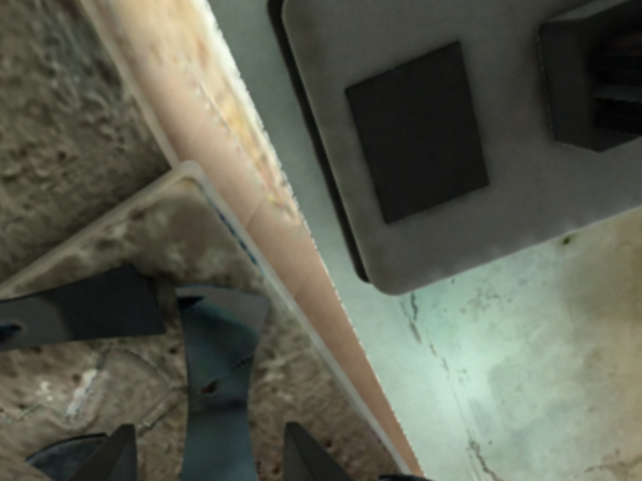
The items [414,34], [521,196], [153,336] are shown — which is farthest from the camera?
[521,196]

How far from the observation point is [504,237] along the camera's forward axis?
77.8 cm

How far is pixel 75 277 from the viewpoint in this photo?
9.6 cm

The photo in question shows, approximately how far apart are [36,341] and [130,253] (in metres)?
0.03

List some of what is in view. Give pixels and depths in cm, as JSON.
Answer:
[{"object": "dark strap", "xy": [221, 369], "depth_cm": 11.0}]

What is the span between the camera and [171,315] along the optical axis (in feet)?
0.34

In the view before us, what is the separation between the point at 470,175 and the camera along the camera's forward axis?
72.3 cm

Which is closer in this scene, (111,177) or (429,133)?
(111,177)

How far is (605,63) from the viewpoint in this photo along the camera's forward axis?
0.59 metres

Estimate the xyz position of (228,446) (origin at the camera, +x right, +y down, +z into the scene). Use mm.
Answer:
(-23, 51, 118)

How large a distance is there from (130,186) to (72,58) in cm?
3.0

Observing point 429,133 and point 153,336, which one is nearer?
point 153,336

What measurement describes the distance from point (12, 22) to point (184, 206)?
5.2cm

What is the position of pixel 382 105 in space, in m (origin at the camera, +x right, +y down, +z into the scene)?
(0.070, -0.173, 0.660)

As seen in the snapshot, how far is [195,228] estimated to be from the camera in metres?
0.10

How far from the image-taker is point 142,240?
0.10 metres

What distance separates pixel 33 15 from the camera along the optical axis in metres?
0.09

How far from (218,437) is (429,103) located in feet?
2.04
